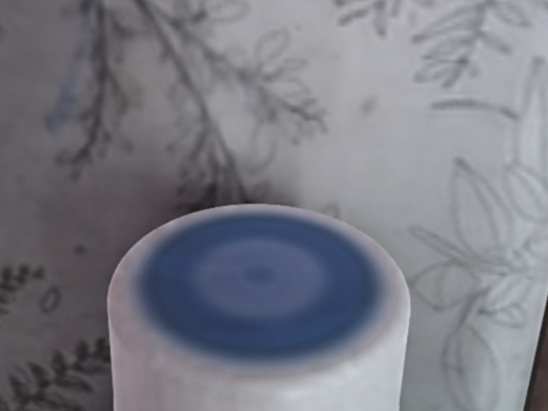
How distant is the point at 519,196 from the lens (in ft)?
0.319

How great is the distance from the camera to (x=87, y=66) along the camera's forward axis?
88 millimetres

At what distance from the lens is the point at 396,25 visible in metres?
0.085

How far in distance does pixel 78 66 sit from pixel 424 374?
0.075 meters

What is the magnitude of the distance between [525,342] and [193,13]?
0.075m

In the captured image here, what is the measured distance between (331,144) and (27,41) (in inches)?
1.74

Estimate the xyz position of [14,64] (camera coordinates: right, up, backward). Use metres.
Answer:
(-0.036, 0.019, -0.088)

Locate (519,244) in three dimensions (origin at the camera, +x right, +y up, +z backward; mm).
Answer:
(37, -6, -101)

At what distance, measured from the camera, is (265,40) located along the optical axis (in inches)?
3.39

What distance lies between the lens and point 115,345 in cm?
6.1

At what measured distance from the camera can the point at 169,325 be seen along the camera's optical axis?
0.195 feet

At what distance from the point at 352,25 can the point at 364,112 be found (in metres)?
0.013

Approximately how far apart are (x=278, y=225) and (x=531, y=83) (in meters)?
0.042

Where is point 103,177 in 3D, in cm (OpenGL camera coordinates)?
(-2.5, 0.4, -9.7)

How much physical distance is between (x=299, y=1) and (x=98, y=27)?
2.7 centimetres

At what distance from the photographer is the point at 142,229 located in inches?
3.99

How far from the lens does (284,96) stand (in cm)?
9.0

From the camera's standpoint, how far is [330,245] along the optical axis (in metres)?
0.071
